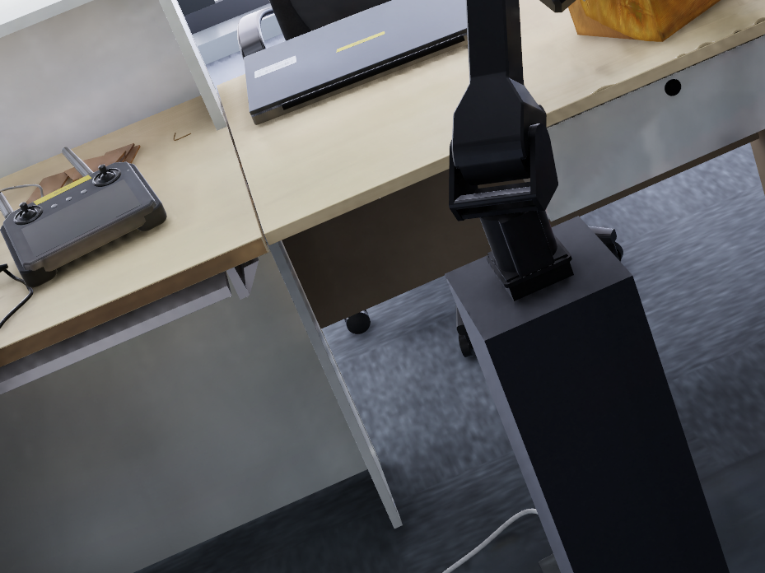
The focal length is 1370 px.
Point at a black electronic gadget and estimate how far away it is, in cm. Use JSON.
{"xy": [53, 225], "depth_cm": 166.7}
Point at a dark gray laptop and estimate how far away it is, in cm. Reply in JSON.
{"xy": [409, 23], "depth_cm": 196.1}
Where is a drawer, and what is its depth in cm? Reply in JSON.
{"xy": [621, 160], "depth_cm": 162.1}
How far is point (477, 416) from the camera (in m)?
2.40
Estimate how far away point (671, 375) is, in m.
2.32
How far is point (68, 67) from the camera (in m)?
2.02
